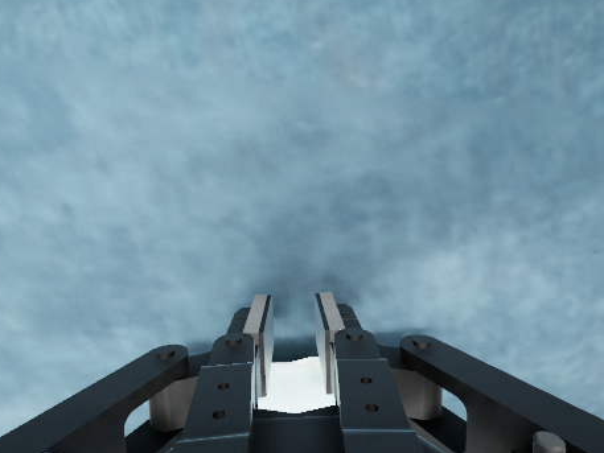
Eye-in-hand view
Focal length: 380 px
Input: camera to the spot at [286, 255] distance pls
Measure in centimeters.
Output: approx. 15.4cm
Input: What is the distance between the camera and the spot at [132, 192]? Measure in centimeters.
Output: approx. 14.0cm
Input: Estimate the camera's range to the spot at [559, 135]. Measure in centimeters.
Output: approx. 14.2cm
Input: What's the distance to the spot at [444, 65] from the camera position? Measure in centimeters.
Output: approx. 13.0cm
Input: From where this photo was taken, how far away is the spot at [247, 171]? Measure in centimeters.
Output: approx. 14.0cm
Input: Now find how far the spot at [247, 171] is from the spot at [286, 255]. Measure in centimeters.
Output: approx. 3.8cm
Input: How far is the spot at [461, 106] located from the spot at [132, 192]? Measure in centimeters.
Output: approx. 12.5cm
